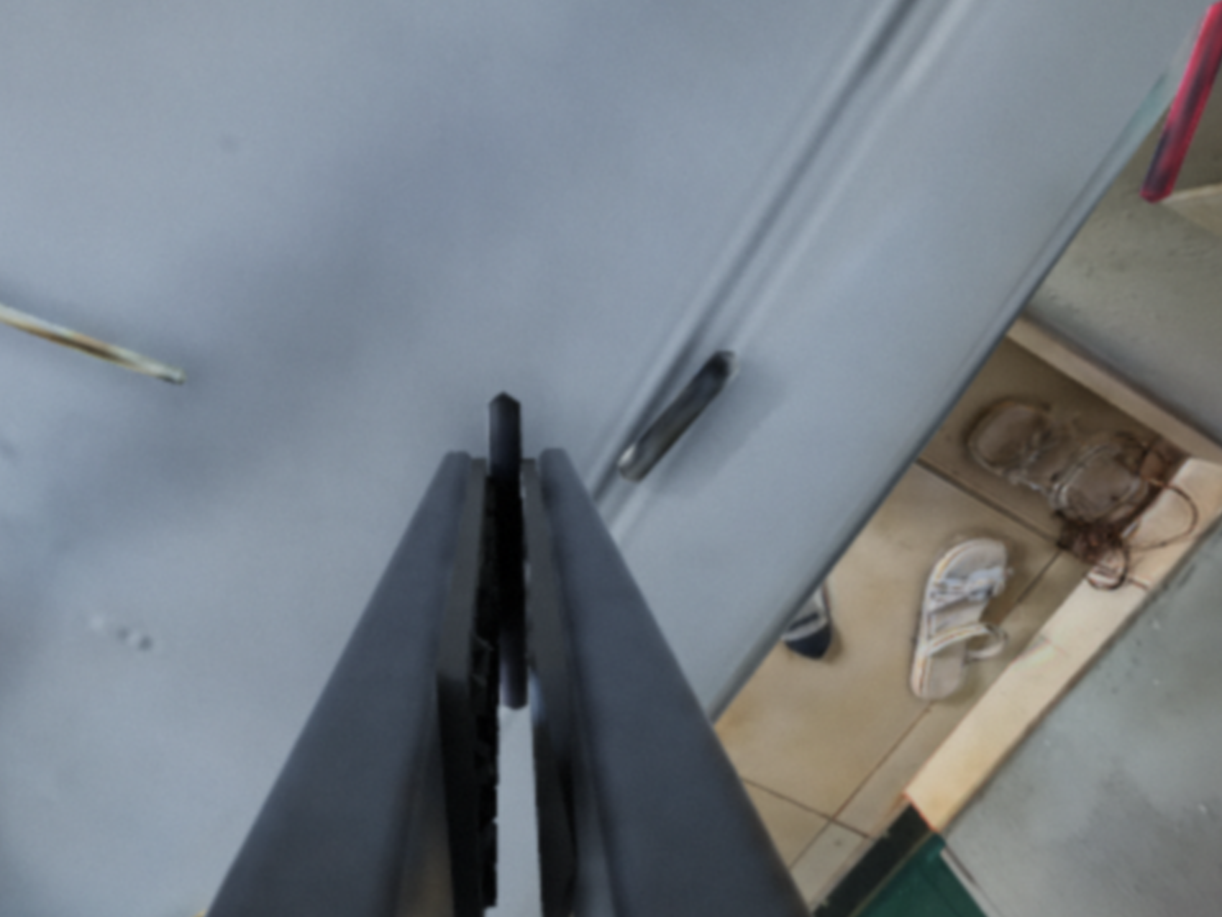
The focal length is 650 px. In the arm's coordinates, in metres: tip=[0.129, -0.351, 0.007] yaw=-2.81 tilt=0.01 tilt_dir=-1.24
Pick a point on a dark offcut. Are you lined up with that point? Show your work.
Dark offcut: pixel (687, 413)
Spot straight below the gripper: (507, 473)
Error right in the image ≈ 0.032 m
Error up in the image ≈ 0.011 m
Image right, in the arm's axes = (cos(yaw), sin(yaw)) = (cos(-2.81), sin(-2.81)) = (-0.946, -0.326)
Image up, in the arm's axes = (-sin(yaw), cos(yaw)) = (0.326, -0.946)
Move = error right × image right + error up × image up = 0.032 × (-0.946, -0.326) + 0.011 × (0.326, -0.946) = (-0.027, -0.021) m
New position = tip + move = (0.129, -0.351) + (-0.027, -0.021) = (0.102, -0.372) m
Length of the move = √((-0.027)² + (-0.021)²) = 0.034 m
Lined up (within 0.02 m)? 0.034 ≥ 0.02, so no
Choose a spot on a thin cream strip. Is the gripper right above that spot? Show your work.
Thin cream strip: pixel (178, 372)
Spot straight below the gripper: (507, 473)
Error right in the image ≈ -0.056 m
Error up in the image ≈ 0.020 m
Image right, in the arm's axes = (cos(yaw), sin(yaw)) = (cos(-2.81), sin(-2.81)) = (-0.946, -0.326)
Image up, in the arm's axes = (-sin(yaw), cos(yaw)) = (0.326, -0.946)
Move = error right × image right + error up × image up = -0.056 × (-0.946, -0.326) + 0.020 × (0.326, -0.946) = (0.059, -0.001) m
New position = tip + move = (0.129, -0.351) + (0.059, -0.001) = (0.188, -0.352) m
Length of the move = √(0.059² + (-0.001)²) = 0.059 m
Lined up (within 0.02 m)? 0.059 ≥ 0.02, so no
